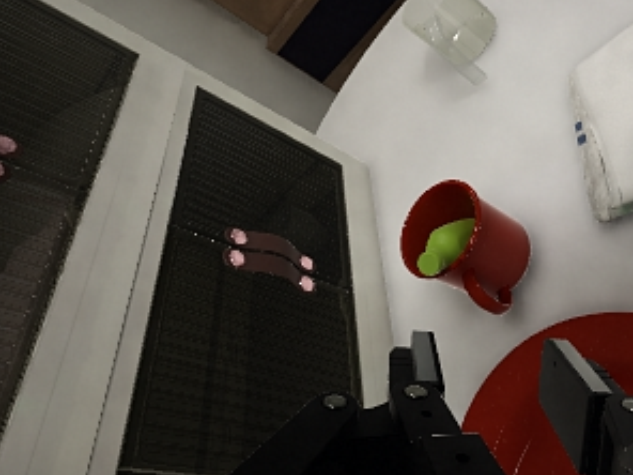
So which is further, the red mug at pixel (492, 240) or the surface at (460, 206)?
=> The surface at (460, 206)
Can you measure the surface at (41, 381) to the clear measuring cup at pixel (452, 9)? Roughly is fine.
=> 50 centimetres
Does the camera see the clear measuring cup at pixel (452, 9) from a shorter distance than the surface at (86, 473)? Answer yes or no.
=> No
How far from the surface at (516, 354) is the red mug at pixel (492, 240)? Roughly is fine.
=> 9 centimetres
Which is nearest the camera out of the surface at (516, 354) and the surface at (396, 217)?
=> The surface at (516, 354)
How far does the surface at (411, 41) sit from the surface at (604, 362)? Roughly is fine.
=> 55 centimetres
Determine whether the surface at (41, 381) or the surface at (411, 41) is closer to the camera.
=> The surface at (41, 381)
